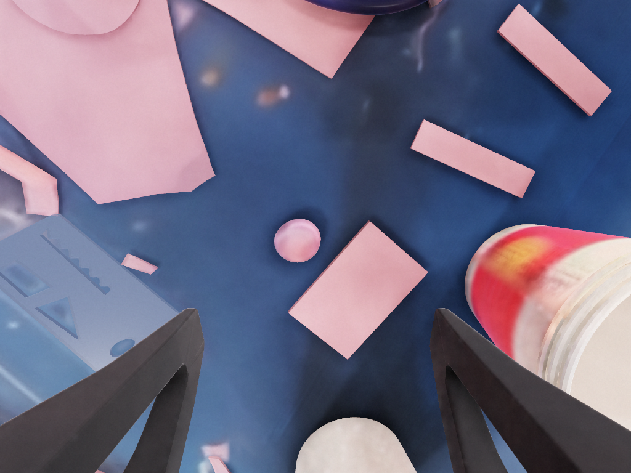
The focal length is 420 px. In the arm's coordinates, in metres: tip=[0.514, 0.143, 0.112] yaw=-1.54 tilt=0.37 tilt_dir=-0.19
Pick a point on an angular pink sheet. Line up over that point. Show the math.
Angular pink sheet: pixel (151, 135)
Going straight down, the gripper lands at: (305, 261)
Offset right in the picture ≈ -0.061 m
Offset up in the picture ≈ 0.054 m
Picture right, in the arm's axes = (cos(yaw), sin(yaw)) = (cos(-1.54), sin(-1.54)) = (0.031, -1.000)
Picture up, in the arm's axes = (-sin(yaw), cos(yaw)) = (1.000, 0.031)
Move = offset right × picture right + offset up × picture up = -0.061 × (0.031, -1.000) + 0.054 × (1.000, 0.031) = (0.052, 0.063) m
New position = tip + move = (0.514, 0.143) + (0.052, 0.063) = (0.566, 0.206) m
Distance to move = √(0.052² + 0.063²) = 0.082 m
Lined up before the move (within 0.02 m)? 0.082 ≥ 0.02, so no
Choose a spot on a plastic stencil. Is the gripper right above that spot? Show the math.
Plastic stencil: pixel (128, 316)
Going straight down, the gripper lands at: (305, 261)
Offset right in the picture ≈ -0.078 m
Offset up in the picture ≈ -0.022 m
Picture right, in the arm's axes = (cos(yaw), sin(yaw)) = (cos(-1.54), sin(-1.54)) = (0.031, -1.000)
Picture up, in the arm's axes = (-sin(yaw), cos(yaw)) = (1.000, 0.031)
Move = offset right × picture right + offset up × picture up = -0.078 × (0.031, -1.000) + (-0.022) × (1.000, 0.031) = (-0.024, 0.077) m
New position = tip + move = (0.514, 0.143) + (-0.024, 0.077) = (0.490, 0.220) m
Distance to move = √((-0.024)² + 0.077²) = 0.081 m
Lined up (within 0.02 m)? 0.081 ≥ 0.02, so no
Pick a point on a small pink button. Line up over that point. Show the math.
Small pink button: pixel (299, 240)
Going straight down, the gripper lands at: (305, 261)
Offset right in the picture ≈ -0.004 m
Offset up in the picture ≈ 0.011 m
Picture right, in the arm's axes = (cos(yaw), sin(yaw)) = (cos(-1.54), sin(-1.54)) = (0.031, -1.000)
Picture up, in the arm's axes = (-sin(yaw), cos(yaw)) = (1.000, 0.031)
Move = offset right × picture right + offset up × picture up = -0.004 × (0.031, -1.000) + 0.011 × (1.000, 0.031) = (0.011, 0.004) m
New position = tip + move = (0.514, 0.143) + (0.011, 0.004) = (0.525, 0.147) m
Distance to move = √(0.011² + 0.004²) = 0.012 m
Lined up before the move (within 0.02 m)? 0.012 < 0.02, so yes
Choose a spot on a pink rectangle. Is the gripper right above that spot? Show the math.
Pink rectangle: pixel (341, 287)
Going straight down, the gripper lands at: (305, 261)
Offset right in the picture ≈ 0.015 m
Offset up in the picture ≈ -0.011 m
Picture right, in the arm's axes = (cos(yaw), sin(yaw)) = (cos(-1.54), sin(-1.54)) = (0.031, -1.000)
Picture up, in the arm's axes = (-sin(yaw), cos(yaw)) = (1.000, 0.031)
Move = offset right × picture right + offset up × picture up = 0.015 × (0.031, -1.000) + (-0.011) × (1.000, 0.031) = (-0.011, -0.015) m
New position = tip + move = (0.514, 0.143) + (-0.011, -0.015) = (0.503, 0.128) m
Distance to move = √((-0.011)² + (-0.015)²) = 0.019 m
Lined up (within 0.02 m)? 0.019 < 0.02, so yes
